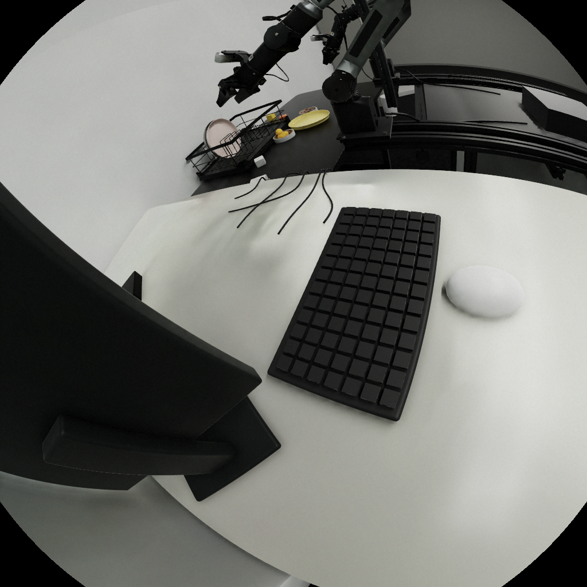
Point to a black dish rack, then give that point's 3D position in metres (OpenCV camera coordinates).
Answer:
(227, 143), at (-0.225, -0.514, 0.723)

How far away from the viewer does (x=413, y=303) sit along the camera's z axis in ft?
0.765

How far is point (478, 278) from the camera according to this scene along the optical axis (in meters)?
0.204

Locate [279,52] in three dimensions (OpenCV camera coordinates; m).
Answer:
(-0.029, -0.494, 0.336)

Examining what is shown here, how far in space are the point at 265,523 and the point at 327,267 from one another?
0.308 m

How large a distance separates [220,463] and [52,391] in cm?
19.4

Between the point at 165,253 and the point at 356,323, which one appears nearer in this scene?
the point at 356,323

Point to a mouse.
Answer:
[486,296]

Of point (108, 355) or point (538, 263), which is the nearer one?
point (108, 355)

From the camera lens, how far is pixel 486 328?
20.4cm

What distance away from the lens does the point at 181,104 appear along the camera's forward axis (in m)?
0.775

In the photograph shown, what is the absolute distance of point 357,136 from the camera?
1.480ft

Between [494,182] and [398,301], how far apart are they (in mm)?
296

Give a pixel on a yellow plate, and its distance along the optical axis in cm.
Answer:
[300,121], 91.1 cm

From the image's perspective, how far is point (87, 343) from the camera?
86mm

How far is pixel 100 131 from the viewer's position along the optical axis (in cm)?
53.6

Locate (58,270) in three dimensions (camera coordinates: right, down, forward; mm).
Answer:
(-90, -9, 64)

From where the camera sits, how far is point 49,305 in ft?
0.219

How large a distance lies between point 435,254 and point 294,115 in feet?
3.741

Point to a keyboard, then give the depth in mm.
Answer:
(370,312), 247 mm

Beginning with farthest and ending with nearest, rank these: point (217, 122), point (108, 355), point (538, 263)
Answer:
point (217, 122) > point (538, 263) > point (108, 355)
